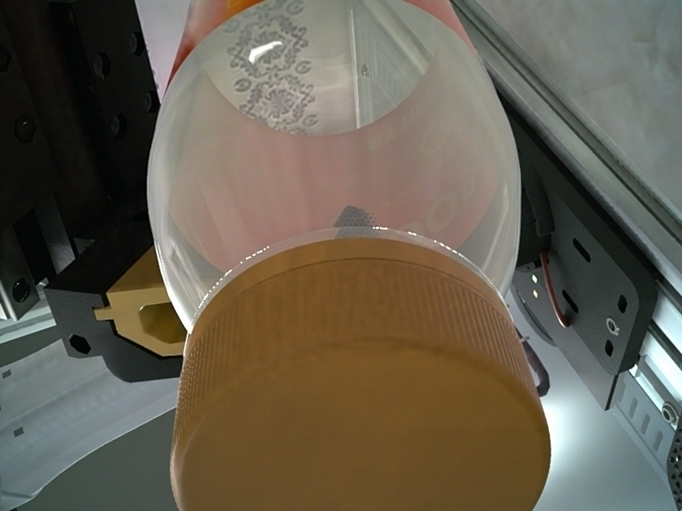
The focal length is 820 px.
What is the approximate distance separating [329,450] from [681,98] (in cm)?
28.3

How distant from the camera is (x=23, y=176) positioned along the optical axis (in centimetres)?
17.7

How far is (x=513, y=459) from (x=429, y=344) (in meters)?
0.018

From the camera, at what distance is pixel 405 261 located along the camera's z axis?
8.5 centimetres

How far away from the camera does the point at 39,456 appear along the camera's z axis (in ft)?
1.363

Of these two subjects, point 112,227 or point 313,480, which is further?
point 112,227

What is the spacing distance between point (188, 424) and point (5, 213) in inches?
4.42

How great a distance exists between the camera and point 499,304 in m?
0.090

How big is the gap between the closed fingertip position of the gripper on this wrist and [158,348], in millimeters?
94

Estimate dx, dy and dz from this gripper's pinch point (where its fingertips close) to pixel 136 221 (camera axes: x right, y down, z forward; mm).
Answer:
(-49, -29, 102)

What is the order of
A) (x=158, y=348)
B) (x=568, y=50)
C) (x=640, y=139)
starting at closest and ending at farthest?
(x=158, y=348) < (x=640, y=139) < (x=568, y=50)

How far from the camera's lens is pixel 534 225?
42.5cm

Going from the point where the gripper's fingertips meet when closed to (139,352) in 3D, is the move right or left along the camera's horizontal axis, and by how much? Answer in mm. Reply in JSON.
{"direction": "left", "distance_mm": 45}

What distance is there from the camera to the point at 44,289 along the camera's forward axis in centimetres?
18.0

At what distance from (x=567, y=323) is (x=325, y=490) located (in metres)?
0.378

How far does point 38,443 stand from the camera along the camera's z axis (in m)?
0.406

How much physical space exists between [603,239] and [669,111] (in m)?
0.080

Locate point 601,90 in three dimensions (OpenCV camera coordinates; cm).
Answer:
(11.7, -7.4, 36.9)

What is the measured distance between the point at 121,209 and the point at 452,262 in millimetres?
137

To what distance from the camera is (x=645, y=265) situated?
1.252ft

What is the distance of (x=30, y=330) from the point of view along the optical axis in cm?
78.4

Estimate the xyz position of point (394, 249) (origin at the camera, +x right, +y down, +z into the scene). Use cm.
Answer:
(0.6, -0.1, 8.6)

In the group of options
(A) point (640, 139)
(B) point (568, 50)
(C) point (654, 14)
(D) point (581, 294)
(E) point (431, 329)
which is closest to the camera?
(E) point (431, 329)

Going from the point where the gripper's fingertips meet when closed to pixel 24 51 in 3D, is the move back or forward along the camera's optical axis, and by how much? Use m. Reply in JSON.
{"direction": "forward", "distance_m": 0.080}

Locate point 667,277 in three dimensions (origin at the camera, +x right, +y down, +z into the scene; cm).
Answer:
(14.7, 1.0, 37.1)

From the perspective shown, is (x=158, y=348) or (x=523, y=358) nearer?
(x=523, y=358)

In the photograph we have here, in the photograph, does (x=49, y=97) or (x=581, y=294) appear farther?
(x=581, y=294)
